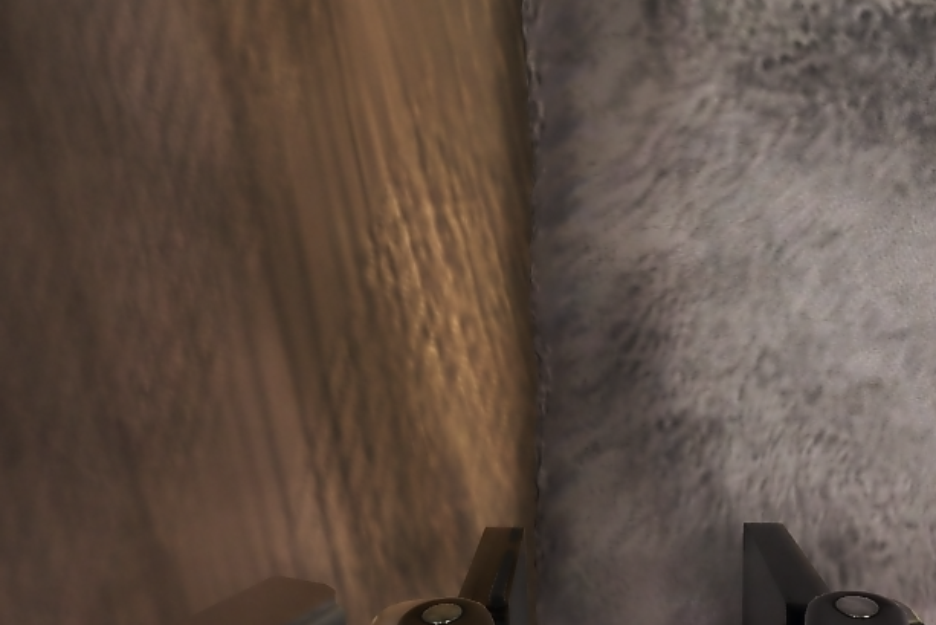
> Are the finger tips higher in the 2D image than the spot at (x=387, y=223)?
no
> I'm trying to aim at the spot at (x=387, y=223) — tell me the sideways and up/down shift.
4.3 cm to the left; 6.3 cm up
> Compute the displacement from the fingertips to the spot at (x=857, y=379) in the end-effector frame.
4.6 cm to the right; 3.2 cm up; 2.1 cm forward
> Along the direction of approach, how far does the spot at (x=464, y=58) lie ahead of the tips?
1.1 cm
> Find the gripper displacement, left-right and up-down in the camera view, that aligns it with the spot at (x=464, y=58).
3.0 cm to the left; 9.3 cm up
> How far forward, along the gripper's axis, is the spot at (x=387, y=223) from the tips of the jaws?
0.8 cm
